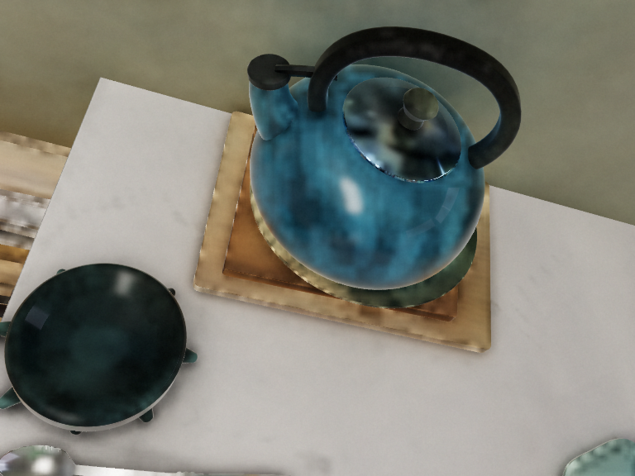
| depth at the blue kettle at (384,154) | 47.6 centimeters |
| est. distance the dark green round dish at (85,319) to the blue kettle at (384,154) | 25.9 centimeters |
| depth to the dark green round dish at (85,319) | 49.5 centimeters |
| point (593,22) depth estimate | 53.1 centimeters |
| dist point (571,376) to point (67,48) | 57.8 centimeters |
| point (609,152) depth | 65.7 centimeters |
